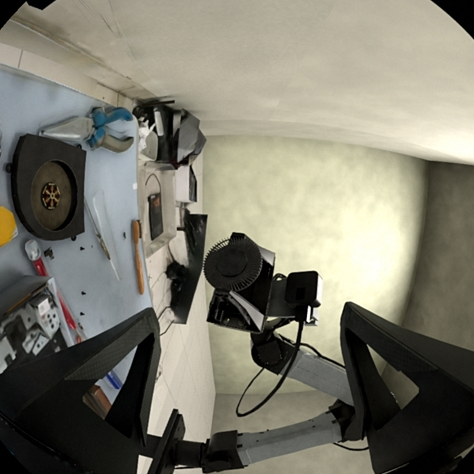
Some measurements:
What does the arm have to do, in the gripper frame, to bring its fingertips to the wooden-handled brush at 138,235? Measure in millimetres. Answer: left 164 millimetres, down 49 millimetres, forward 216 millimetres
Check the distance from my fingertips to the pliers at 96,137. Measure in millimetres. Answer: 235 millimetres
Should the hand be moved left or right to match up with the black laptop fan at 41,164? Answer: left
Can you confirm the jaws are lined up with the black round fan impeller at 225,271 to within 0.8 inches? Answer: no
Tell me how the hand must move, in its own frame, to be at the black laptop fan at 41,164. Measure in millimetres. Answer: left 161 millimetres, up 78 millimetres, forward 60 millimetres
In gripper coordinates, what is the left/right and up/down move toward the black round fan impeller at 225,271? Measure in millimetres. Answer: left 21 millimetres, down 41 millimetres
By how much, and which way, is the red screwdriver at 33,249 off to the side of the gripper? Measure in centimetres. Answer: left 16.3 centimetres
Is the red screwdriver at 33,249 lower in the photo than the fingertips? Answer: no
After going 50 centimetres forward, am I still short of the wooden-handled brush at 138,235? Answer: no
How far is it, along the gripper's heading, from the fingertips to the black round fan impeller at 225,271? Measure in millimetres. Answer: 107 millimetres
